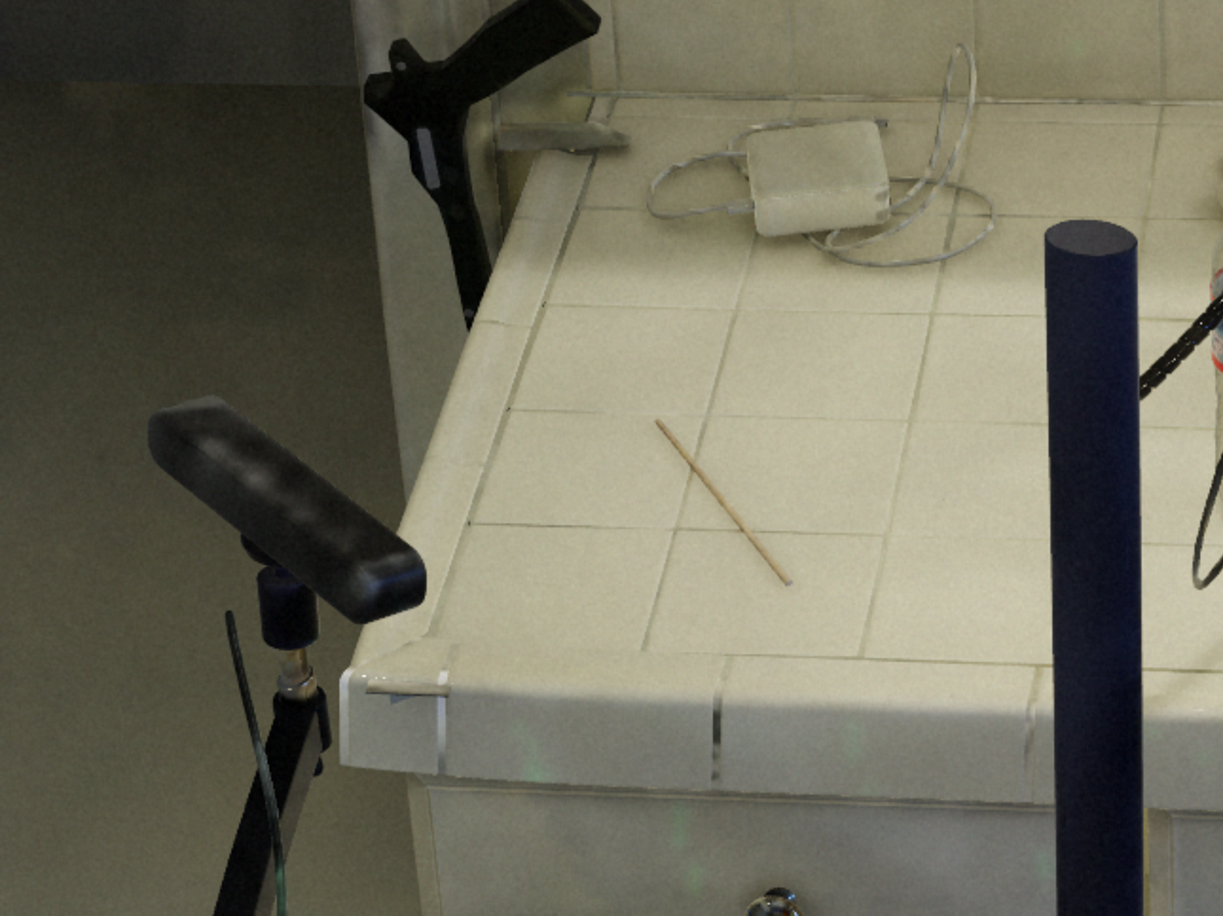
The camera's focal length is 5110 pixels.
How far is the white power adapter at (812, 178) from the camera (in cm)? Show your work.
True span ≈ 7.9 cm
Edges: (751, 185), (887, 170)
Span in the image = sqrt((887 - 751)^2 + (185 - 170)^2) = 137 px
Distance = focal length * true span / span in the image = 5110 * 7.9 / 137 = 294.7 cm
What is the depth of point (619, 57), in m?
3.092
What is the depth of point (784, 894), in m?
2.628
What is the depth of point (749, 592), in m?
2.640
